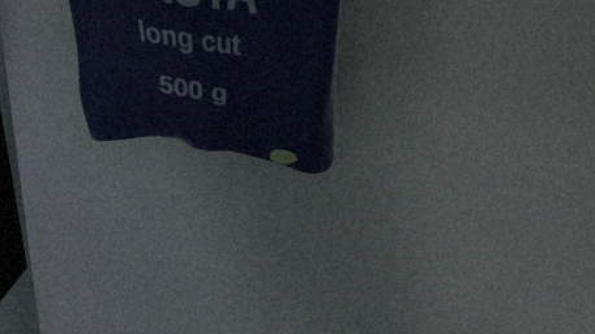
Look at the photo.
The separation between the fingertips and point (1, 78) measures 0.209 m.
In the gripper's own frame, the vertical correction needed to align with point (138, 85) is 0.024 m down.
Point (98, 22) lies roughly 0.124 m from the fingertips.
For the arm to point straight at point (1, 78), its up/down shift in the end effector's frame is 0.039 m down.
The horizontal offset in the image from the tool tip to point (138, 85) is 0.061 m left.
